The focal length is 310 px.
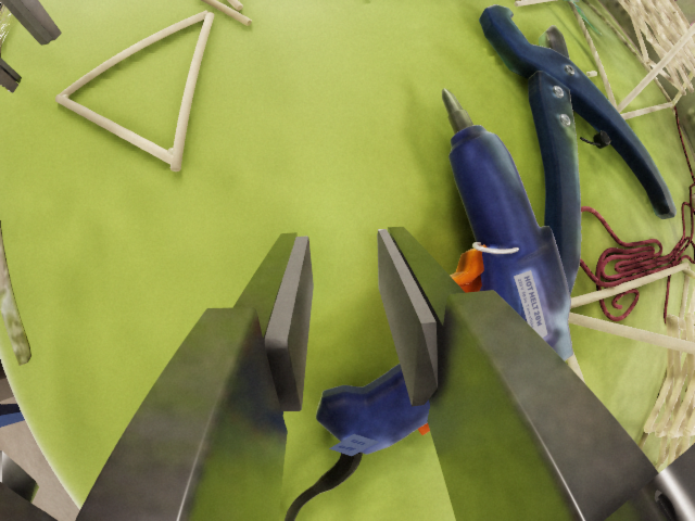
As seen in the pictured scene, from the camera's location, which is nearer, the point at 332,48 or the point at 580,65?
the point at 332,48

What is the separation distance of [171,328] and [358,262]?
8.1 centimetres

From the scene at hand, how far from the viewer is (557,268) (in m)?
0.11

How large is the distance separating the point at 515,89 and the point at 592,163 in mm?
68

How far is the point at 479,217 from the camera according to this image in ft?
0.37

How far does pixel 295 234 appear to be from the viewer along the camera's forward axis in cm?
7.5

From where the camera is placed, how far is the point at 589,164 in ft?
0.48

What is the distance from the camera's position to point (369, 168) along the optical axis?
12.8 centimetres

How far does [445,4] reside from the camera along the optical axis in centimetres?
14.6

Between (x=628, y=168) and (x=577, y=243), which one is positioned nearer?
(x=577, y=243)

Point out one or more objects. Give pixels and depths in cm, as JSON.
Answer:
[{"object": "blue pipe cutter", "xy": [553, 88], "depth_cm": 13.0}, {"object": "dark red yarn", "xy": [617, 283], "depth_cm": 13.5}, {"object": "black power cord", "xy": [343, 472], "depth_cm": 10.0}, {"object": "skewer pyramid", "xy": [639, 87], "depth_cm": 13.1}]

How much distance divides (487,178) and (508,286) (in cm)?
4.1

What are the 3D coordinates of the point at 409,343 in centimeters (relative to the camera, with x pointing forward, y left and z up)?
(4.5, -0.9, -1.2)

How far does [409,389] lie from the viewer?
0.05 metres

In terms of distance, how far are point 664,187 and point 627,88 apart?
0.340 ft

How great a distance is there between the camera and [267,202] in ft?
0.40

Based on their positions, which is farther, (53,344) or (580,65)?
(580,65)

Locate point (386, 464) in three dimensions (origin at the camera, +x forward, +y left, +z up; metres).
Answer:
(0.118, -0.017, -0.090)
